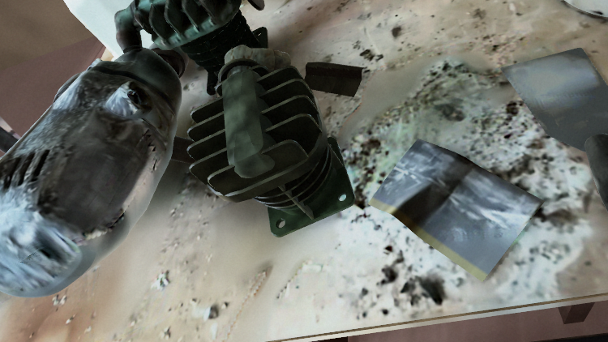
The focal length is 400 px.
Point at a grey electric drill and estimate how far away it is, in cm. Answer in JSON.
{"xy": [79, 142], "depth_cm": 29.3}
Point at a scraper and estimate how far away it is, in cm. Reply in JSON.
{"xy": [550, 94], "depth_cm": 34.3}
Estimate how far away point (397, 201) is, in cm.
32.7
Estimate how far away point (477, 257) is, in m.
0.288
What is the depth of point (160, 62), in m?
0.434
